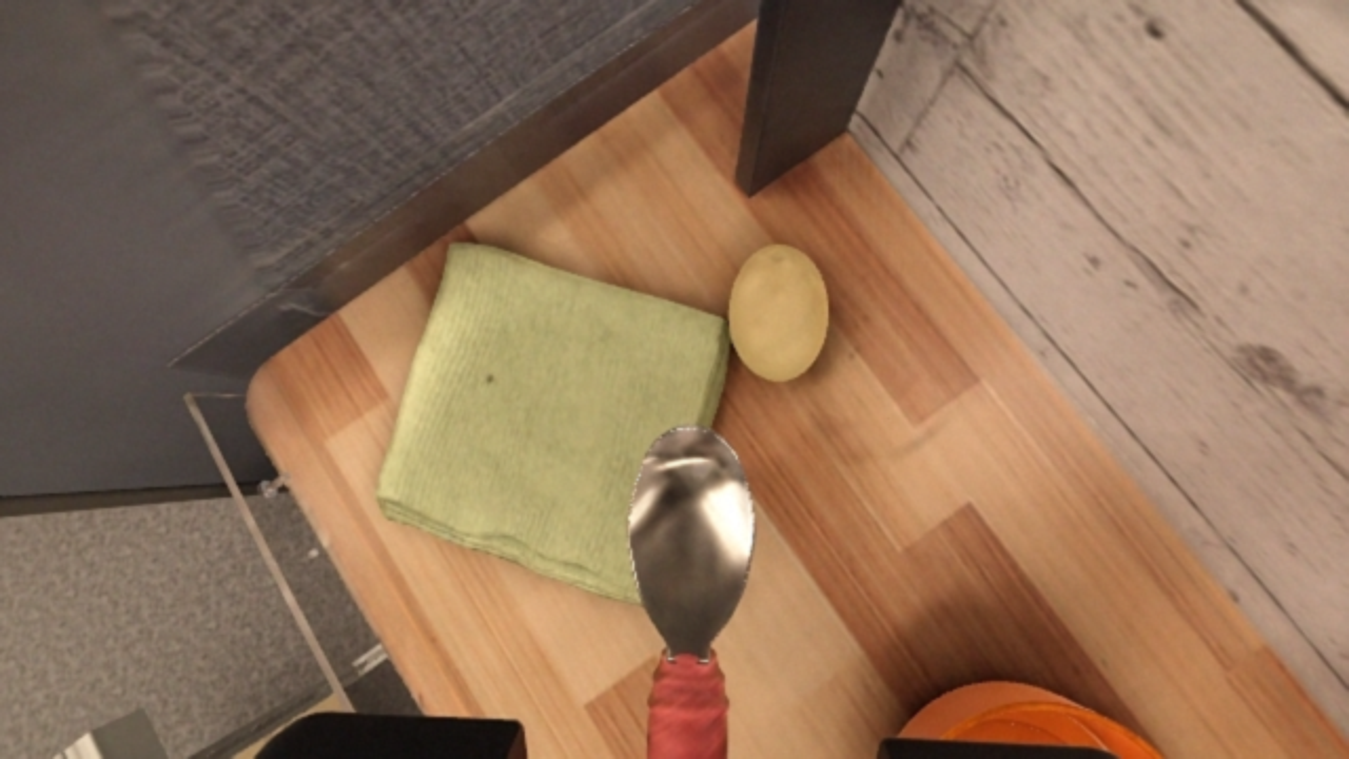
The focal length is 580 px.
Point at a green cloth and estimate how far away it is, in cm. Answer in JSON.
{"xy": [490, 405], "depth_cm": 20.6}
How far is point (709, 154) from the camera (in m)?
0.222
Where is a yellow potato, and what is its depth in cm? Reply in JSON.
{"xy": [778, 336], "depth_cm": 18.2}
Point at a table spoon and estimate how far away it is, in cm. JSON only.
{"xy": [705, 561], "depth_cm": 14.2}
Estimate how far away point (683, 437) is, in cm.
14.4
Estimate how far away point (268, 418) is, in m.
0.220
